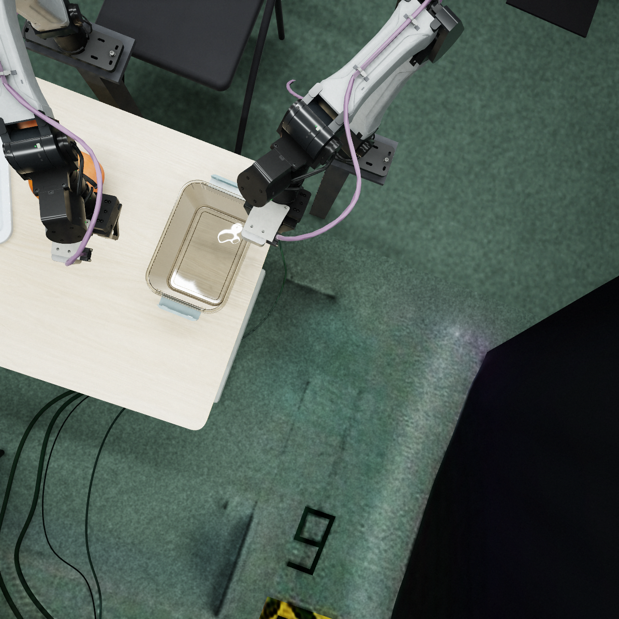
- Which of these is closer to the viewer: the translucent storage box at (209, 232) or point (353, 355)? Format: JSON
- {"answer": "translucent storage box at (209, 232)"}
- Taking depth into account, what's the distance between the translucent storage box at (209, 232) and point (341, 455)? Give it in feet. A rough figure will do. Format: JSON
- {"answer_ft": 3}
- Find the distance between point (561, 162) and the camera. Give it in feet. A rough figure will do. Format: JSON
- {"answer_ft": 6}
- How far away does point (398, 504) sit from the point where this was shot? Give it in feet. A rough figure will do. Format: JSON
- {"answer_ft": 6}
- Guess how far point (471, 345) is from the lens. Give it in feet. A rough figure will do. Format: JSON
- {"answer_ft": 6}
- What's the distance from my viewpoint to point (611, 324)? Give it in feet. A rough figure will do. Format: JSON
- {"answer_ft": 4}
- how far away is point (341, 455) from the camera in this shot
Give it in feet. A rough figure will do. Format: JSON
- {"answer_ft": 6}
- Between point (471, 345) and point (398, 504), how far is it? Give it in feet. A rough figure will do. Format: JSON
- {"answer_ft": 2}
